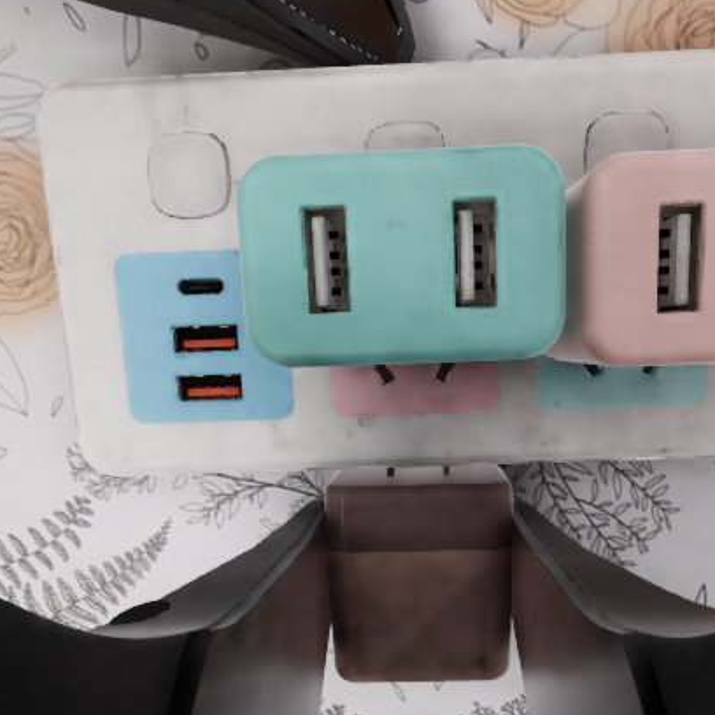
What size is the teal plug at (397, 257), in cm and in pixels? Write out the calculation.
Real span ≈ 3.9 cm
Opposite edges: (240, 265), (565, 249)
Apparent span = √((565 − 240)² + (265 − 249)²) = 325 px
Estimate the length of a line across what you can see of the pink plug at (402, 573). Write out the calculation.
Real span ≈ 4.0 cm
Opposite edges: (328, 575), (511, 572)
Apparent span = √((511 − 328)² + (575 − 572)²) = 183 px
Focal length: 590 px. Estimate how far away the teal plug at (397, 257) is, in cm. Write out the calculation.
Depth = focal length × real span / apparent span = 590 × 3.9 / 325 = 7.1 cm
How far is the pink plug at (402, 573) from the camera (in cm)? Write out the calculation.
Depth = focal length × real span / apparent span = 590 × 4.0 / 183 = 12.9 cm
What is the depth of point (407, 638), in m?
0.13
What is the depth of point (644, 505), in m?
0.15
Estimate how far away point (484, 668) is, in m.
0.13
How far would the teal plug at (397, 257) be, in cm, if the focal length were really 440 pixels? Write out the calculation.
Depth = focal length × real span / apparent span = 440 × 3.9 / 325 = 5.3 cm
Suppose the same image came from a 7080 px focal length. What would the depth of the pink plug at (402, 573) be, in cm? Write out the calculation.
Depth = focal length × real span / apparent span = 7080 × 4.0 / 183 = 154.8 cm
